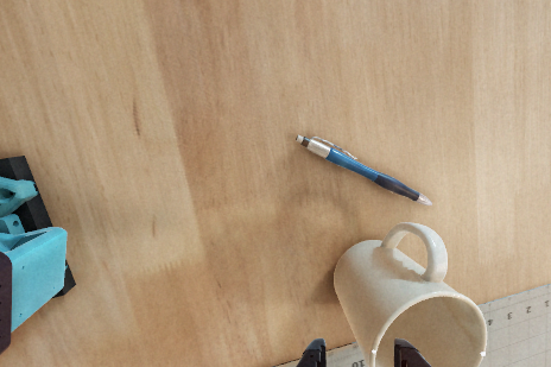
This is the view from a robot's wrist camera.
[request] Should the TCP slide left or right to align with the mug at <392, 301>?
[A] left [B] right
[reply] B
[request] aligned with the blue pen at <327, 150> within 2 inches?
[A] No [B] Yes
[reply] A
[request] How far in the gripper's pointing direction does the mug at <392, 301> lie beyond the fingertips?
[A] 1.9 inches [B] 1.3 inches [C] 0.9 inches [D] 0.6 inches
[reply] B
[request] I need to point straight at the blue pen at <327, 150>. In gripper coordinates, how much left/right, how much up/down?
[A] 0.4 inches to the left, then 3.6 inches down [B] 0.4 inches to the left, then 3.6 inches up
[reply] B
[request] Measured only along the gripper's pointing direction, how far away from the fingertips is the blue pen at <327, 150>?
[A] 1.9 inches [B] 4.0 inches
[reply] B
